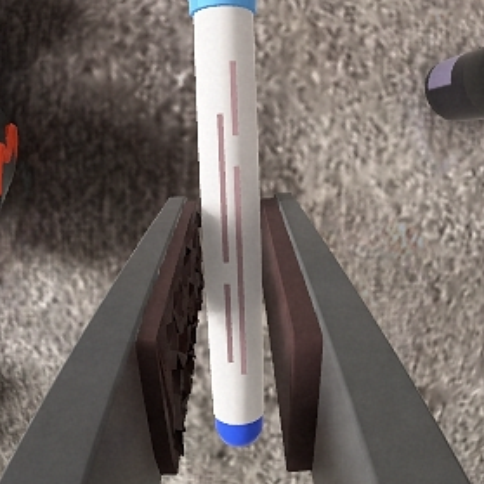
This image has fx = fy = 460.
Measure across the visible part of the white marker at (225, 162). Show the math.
Actual size ≈ 1.1 cm
Edge pixels: (199, 163), (258, 162)
Apparent size = √((258 - 199)² + (163 - 162)²) = 59 px
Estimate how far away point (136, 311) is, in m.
0.048
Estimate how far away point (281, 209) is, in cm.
8.1
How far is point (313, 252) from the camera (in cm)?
6.1
